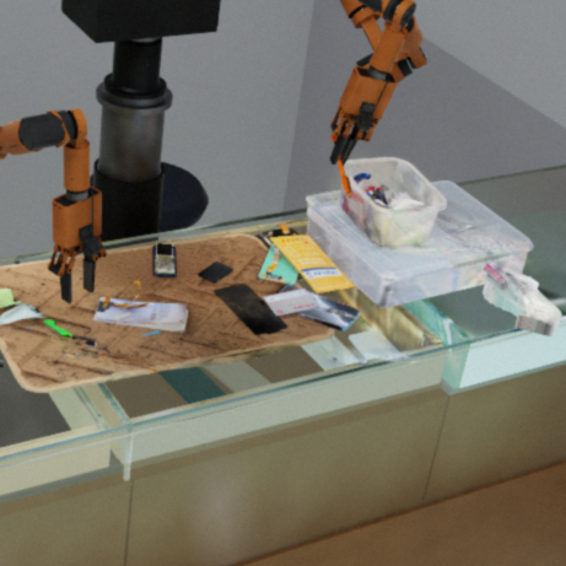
- How far does the white phone display at 143,311 lie from the point of view of this shot? Report lengths in feet.
- around 7.8 feet
- Find the distance between the large clear lidded box at 398,290 and the black screen sheet at 233,296. Report lengths in feet.
- around 1.1 feet
- Judging by depth only, is the crinkled bag at 531,318 nearer to the viewer than the surface at 77,120? Reply YES or NO.
- NO
- Camera-to-black screen sheet at 233,296 range? Report lengths in feet.
- around 8.1 feet
- Tell me the distance between the camera and the large clear lidded box at 398,290. Report lengths in feet.
- around 8.2 feet
